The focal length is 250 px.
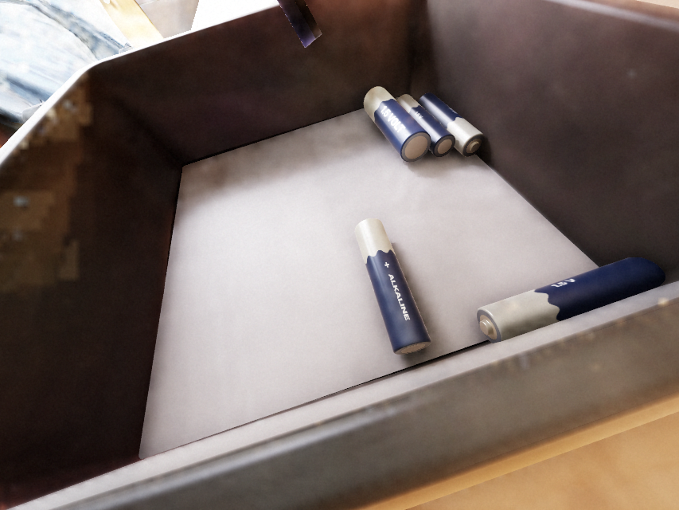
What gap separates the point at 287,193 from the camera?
0.386 ft

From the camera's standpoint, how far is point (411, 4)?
125 millimetres

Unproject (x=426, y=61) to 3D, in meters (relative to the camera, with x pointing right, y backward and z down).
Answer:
(0.044, -0.130, -0.099)

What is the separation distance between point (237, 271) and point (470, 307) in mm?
81

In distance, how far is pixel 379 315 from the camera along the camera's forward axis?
7.8cm

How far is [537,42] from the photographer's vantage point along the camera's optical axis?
0.256 ft

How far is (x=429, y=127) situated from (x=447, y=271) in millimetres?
69

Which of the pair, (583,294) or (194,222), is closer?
(583,294)

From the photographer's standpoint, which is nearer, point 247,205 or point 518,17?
point 518,17

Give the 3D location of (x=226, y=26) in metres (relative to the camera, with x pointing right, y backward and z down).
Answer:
(-0.052, -0.115, -0.104)

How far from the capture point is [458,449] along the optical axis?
0.065 ft

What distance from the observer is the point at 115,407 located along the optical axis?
0.221 ft

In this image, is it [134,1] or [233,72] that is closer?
[233,72]

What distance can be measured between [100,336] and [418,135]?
0.128 metres

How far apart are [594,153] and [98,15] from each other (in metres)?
0.594

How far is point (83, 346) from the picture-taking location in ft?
0.219

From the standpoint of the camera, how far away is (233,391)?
72 millimetres

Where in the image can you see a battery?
(374, 247)
